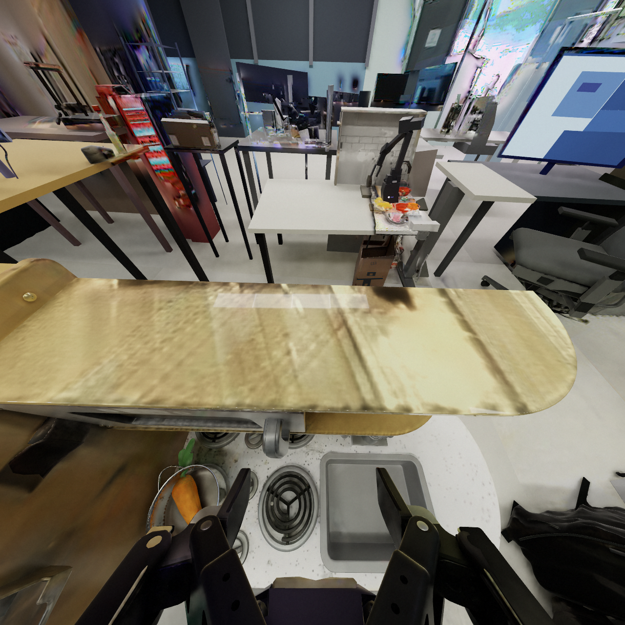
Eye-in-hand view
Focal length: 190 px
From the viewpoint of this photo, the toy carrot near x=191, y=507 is 37.6 cm away.
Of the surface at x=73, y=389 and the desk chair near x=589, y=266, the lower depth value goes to the surface at x=73, y=389.
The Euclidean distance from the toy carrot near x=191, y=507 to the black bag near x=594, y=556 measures 120.3 cm.
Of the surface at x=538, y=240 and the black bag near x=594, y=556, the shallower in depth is the black bag near x=594, y=556.
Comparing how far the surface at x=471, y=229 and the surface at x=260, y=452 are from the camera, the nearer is the surface at x=260, y=452.
